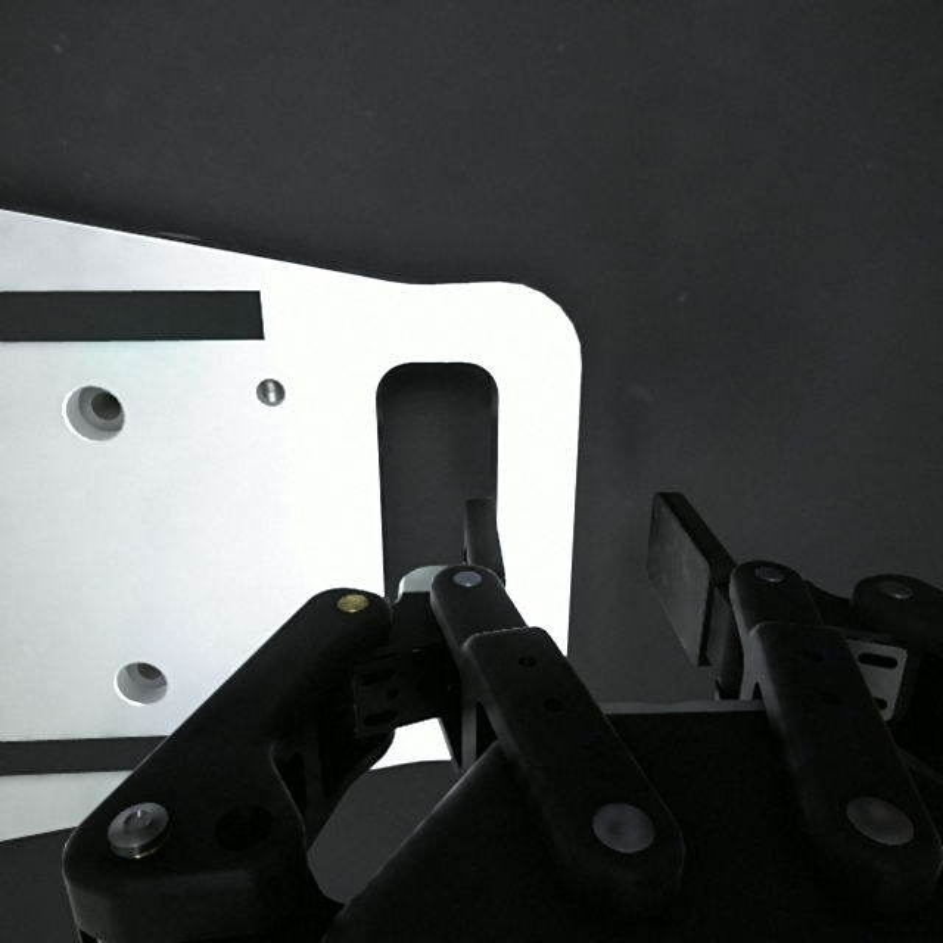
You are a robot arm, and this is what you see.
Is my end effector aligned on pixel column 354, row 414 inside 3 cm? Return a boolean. False
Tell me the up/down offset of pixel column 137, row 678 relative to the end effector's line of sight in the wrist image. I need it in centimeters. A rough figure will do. Move 5 cm down.
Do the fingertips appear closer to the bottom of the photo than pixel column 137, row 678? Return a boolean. False.
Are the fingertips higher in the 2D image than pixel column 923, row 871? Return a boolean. True.
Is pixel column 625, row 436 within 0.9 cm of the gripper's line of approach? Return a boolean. False
